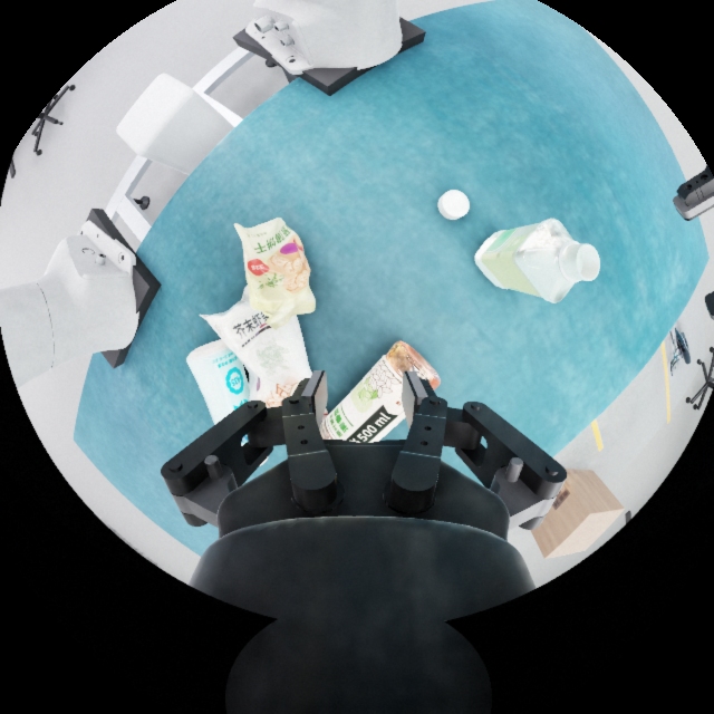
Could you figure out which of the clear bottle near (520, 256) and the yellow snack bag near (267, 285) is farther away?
the yellow snack bag
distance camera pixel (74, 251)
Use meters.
0.207 meters
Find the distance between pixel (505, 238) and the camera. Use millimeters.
233 millimeters
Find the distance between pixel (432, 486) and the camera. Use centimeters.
6.1 centimeters
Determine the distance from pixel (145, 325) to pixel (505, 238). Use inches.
19.0 inches
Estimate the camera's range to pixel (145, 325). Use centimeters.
32.6 centimeters
